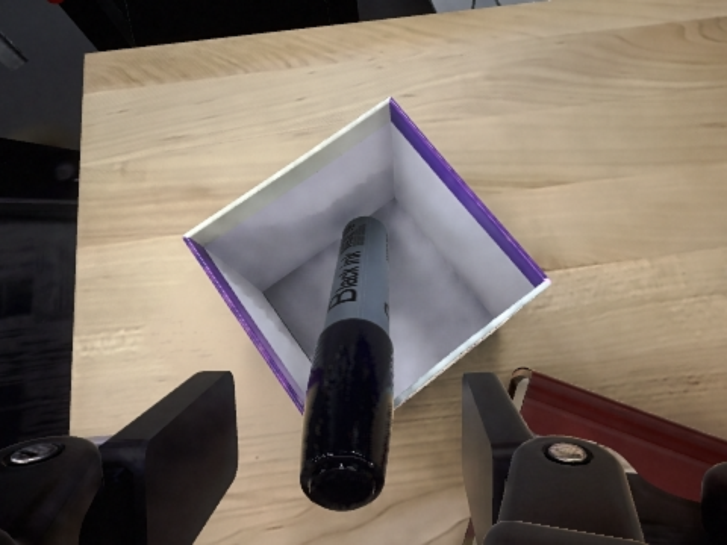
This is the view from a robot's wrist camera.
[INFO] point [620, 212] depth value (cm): 23.1
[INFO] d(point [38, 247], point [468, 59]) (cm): 125.9
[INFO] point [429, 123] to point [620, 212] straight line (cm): 10.4
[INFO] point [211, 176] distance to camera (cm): 25.3
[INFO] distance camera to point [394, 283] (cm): 22.8
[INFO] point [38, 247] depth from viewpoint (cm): 122.2
